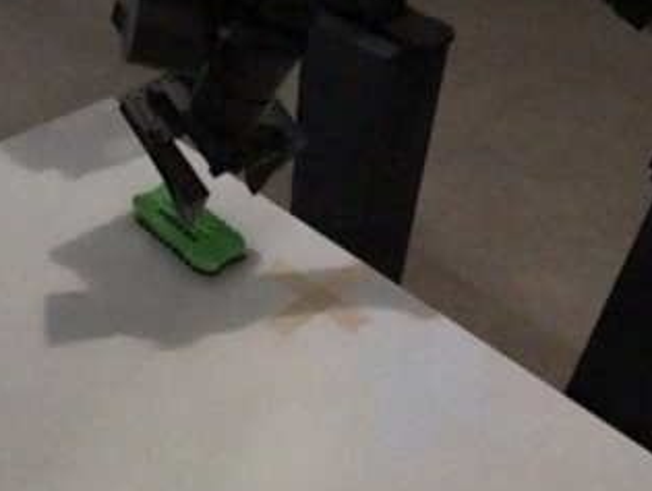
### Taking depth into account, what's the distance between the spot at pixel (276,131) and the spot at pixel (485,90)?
200.0 cm

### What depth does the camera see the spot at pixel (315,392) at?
65.5 cm

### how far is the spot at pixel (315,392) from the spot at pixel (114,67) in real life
203.1 cm

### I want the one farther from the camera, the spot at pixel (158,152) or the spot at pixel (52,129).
The spot at pixel (52,129)

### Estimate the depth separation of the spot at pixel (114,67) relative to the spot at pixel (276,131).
180.4 cm

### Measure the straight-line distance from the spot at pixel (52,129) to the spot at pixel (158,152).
31.6 cm

